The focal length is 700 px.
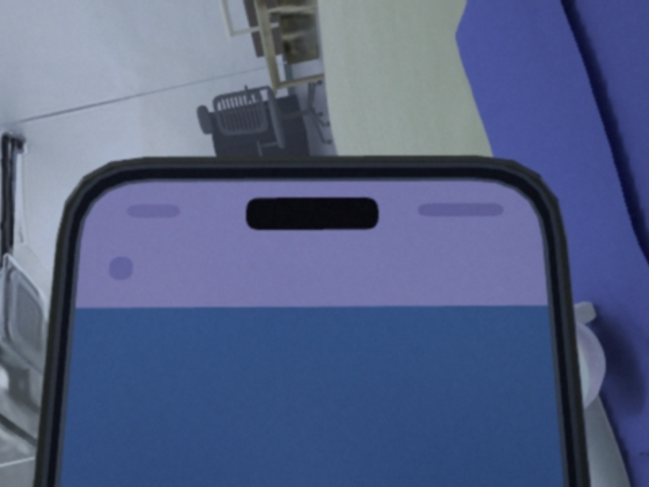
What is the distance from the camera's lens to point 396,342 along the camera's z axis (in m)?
0.10

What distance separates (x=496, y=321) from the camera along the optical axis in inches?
3.97

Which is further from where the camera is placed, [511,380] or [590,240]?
[590,240]

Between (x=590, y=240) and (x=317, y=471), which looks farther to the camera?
(x=590, y=240)

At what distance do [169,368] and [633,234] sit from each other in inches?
11.01

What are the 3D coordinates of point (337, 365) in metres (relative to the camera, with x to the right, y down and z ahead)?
(0.002, 0.017, 0.099)

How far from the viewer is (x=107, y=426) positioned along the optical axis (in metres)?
0.10

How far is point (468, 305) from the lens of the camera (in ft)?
0.33

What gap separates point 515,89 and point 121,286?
0.36 meters

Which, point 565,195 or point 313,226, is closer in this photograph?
point 313,226

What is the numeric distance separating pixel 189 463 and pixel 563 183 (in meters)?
0.33

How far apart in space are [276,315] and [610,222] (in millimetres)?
283

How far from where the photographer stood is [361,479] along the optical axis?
0.312ft

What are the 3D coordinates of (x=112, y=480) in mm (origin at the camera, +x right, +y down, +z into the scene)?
(-29, 32, 95)

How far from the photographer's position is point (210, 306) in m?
0.10

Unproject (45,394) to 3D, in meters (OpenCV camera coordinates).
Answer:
(-0.039, 0.021, 0.098)

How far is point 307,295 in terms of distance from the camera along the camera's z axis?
0.333 ft

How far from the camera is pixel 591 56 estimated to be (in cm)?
34.2

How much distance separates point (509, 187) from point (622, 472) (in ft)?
1.11

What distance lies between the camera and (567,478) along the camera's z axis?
95 millimetres

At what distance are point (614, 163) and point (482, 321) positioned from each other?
0.883 feet
